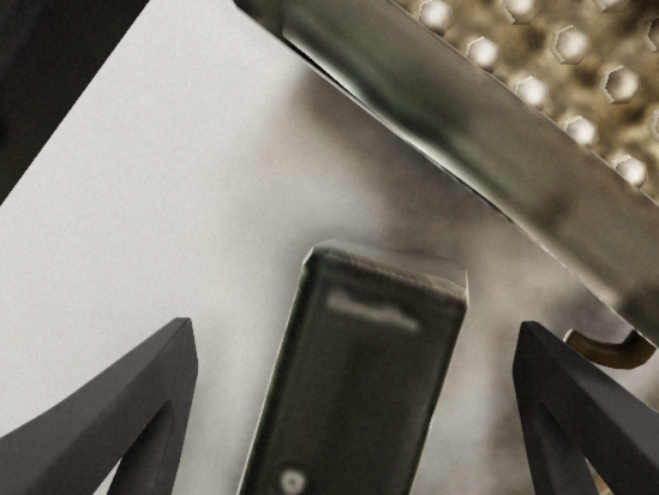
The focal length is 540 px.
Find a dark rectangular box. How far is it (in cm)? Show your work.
Position in the image: (371, 376)
Edge pixels: (272, 366), (435, 413)
Size in pixels = sqrt((435 - 272)**2 + (413 - 366)**2) = 170 px
Physical size ~ 3.5 cm
Depth = focal length * physical size / size in pixels = 540 * 3.5 / 170 = 11.1 cm
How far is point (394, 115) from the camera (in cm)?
6.7
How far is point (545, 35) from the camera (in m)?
0.068
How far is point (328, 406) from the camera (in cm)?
11.3
